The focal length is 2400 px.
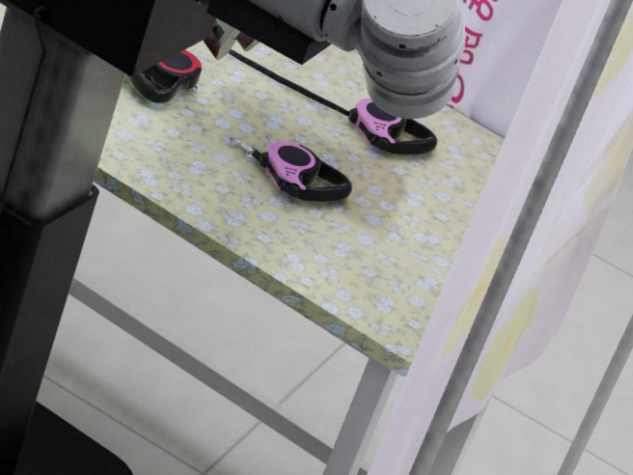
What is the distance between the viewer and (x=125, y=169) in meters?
3.16

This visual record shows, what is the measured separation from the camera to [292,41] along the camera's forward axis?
266.0 centimetres

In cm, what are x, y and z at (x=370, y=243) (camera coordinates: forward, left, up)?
(319.6, -7.1, -0.8)

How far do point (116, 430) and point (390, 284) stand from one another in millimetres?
924

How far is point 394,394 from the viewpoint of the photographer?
4221 millimetres

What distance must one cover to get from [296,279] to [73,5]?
527 mm

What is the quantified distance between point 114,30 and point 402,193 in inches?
28.14

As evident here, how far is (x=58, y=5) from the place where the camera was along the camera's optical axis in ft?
9.03

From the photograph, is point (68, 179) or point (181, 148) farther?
point (181, 148)

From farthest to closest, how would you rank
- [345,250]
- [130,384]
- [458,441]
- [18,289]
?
[130,384], [458,441], [345,250], [18,289]

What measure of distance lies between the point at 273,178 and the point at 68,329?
37.69 inches

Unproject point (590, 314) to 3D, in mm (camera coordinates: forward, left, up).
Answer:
(4620, -525, -147)

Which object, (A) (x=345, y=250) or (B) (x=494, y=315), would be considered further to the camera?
(A) (x=345, y=250)

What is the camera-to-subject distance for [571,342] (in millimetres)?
4523

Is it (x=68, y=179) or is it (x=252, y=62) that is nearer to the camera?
(x=68, y=179)

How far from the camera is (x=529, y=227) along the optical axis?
271.2 centimetres

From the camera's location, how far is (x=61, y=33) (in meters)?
2.77

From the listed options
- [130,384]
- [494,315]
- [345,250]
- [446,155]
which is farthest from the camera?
[130,384]

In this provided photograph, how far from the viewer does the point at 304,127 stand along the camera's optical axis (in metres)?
3.39

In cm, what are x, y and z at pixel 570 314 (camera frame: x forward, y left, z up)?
(459.9, -48.6, -14.6)

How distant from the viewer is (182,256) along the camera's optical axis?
436.8 cm

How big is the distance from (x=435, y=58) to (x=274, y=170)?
0.69m

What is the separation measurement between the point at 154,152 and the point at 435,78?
2.336ft
